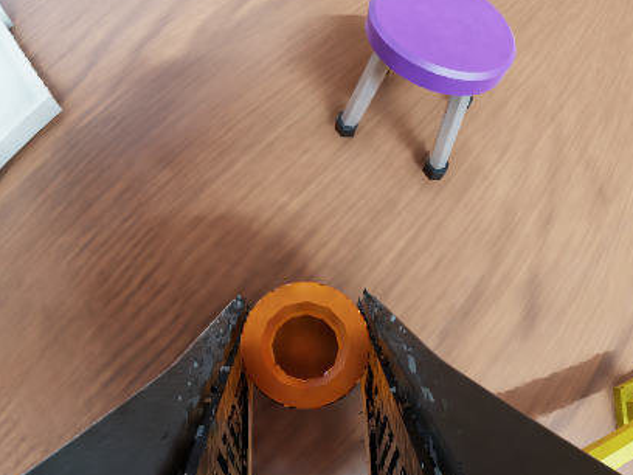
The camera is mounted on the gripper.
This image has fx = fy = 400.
Prompt: Looking at this photo, is the stool at pixel (418, 41) or the surface at (630, 261) farther from where the picture was taken? Reply in plain English.
Response: In this photo, of the stool at pixel (418, 41) and the surface at (630, 261), the more distant one is the surface at (630, 261).

Prompt: Depth comparison between the surface at (169, 44) and the orange tapered cylinder at pixel (317, 360): which is farther? Reply in plain English.
Response: Comparing the orange tapered cylinder at pixel (317, 360) and the surface at (169, 44), the more distant object is the surface at (169, 44).

Prompt: Distance to the surface at (101, 95) exceeds distance to the surface at (352, 334) by how much? (in centimeters) Reply in plain English.
Response: Relative to the surface at (352, 334), the surface at (101, 95) is further back by 7.1 centimeters.

Prompt: What distance separates the surface at (388, 353) from the camera? (in centimeters) Reply in plain English.
Response: The surface at (388, 353) lies at roughly 6.6 centimeters from the camera.

Prompt: From this vantage point, how far off is the surface at (222, 115)? (in centimeters) Reply in plain English.
Response: In this image, the depth of the surface at (222, 115) is roughly 14.4 centimeters.

Prompt: What distance separates the surface at (98, 140) from the camera? (in centimeters) Reply in plain English.
Response: The surface at (98, 140) has a depth from the camera of 13.9 centimeters.

